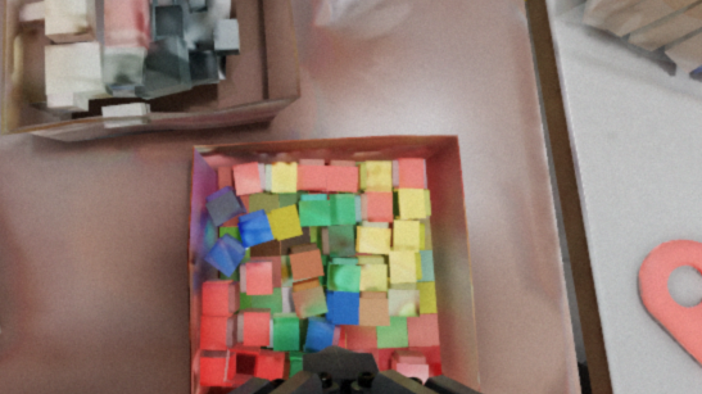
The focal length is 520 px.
How far should the hand move laterally to line up with pixel column 196, row 10 (centimetres)? Just the number. Count right as positive.
-6.4
Can you tell me how I should move the hand, sideways, vertically and forward or back, to get to the block near column 281, row 322 (centimetres)? Just the number. Count right and down and forward as positive.
-2.2, -0.2, 2.9
How far in the gripper's pointing direction does pixel column 196, row 10 lie beyond the fingertips (centimetres)? Just the number.
2.2
Distance from the end of the fingers to the blue block near column 258, row 220, please. (in centimetres) Just the number.
6.8
To aim at pixel column 247, row 365, where should the TCP go, across and up or down (centimetres)? Just the number. Count right and down as positive.
-4.0, 2.0
Is pixel column 272, row 190 leftwards compared to the claw?
Yes.
Going 2.2 centimeters along the direction the fingers point: short of pixel column 247, row 365 still?
Yes.
